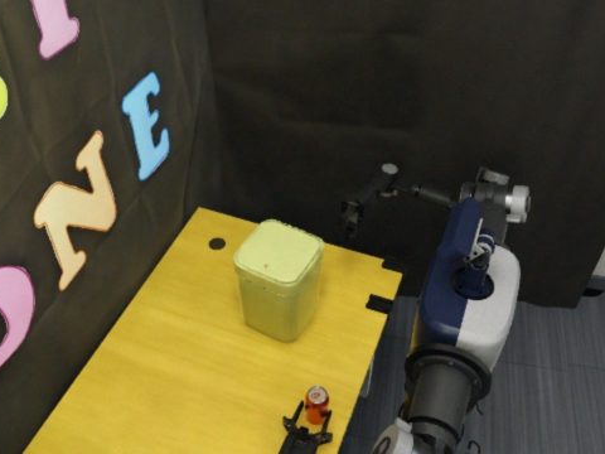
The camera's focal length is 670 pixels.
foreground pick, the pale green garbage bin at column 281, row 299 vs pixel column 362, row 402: The pale green garbage bin at column 281, row 299
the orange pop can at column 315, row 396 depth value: 5.8 ft
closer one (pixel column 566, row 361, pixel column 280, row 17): Pixel column 280, row 17
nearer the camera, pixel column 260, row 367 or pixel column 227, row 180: Pixel column 260, row 367
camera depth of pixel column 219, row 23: 7.4 ft
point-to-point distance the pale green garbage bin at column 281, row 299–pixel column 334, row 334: 0.9 ft
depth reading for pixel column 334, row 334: 6.7 ft
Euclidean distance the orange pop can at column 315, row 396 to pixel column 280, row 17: 4.0 ft
